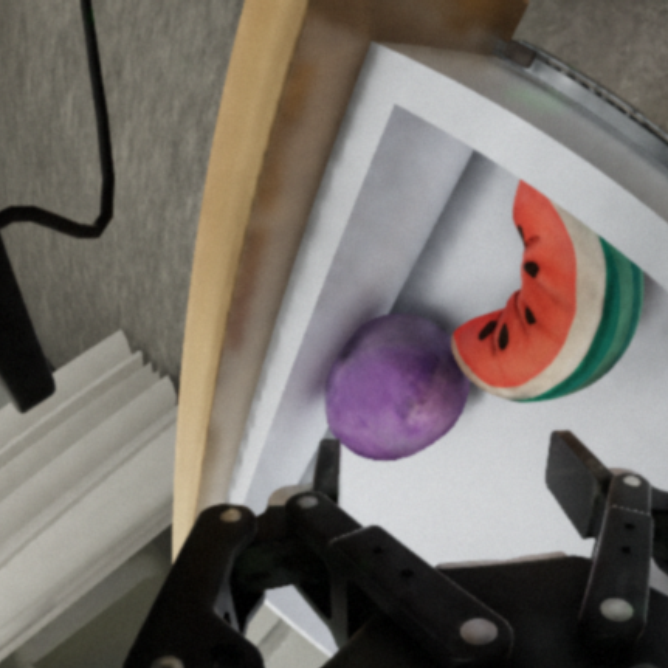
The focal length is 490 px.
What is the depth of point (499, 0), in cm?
14.1
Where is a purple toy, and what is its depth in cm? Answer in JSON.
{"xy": [380, 383], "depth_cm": 21.7}
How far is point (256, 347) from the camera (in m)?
0.187
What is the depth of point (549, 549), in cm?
28.6
